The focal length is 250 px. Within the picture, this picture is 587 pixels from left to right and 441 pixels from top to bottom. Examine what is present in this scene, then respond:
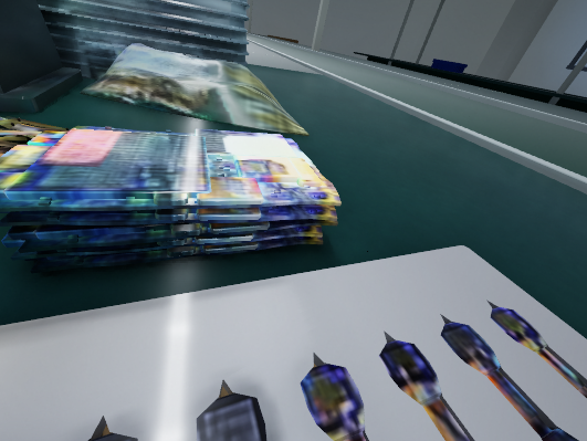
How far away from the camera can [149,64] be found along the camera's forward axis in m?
0.17

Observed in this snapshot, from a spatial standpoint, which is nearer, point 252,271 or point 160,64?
point 252,271

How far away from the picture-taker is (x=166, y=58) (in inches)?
6.88

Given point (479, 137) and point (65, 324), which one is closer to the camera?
point (65, 324)

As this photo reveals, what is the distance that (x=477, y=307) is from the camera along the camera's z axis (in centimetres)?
5.8

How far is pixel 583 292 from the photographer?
3.39 inches

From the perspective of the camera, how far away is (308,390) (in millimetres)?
37

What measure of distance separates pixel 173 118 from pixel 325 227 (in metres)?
0.12

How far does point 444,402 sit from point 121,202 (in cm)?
6.7

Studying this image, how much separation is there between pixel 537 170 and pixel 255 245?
225mm

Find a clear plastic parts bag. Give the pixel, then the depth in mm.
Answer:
(219,93), 158 mm

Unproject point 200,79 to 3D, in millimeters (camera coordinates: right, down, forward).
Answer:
(-66, -99, 172)

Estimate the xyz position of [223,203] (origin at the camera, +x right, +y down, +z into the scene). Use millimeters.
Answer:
(-15, -4, 53)

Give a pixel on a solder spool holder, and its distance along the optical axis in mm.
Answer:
[10, 48], 117 mm

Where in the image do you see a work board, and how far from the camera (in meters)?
(198,339), 0.039 meters

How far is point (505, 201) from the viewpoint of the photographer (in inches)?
5.35

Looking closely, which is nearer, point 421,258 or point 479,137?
point 421,258

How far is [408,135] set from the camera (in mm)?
215

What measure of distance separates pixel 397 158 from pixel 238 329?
151mm

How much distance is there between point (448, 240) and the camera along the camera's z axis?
9.6 centimetres
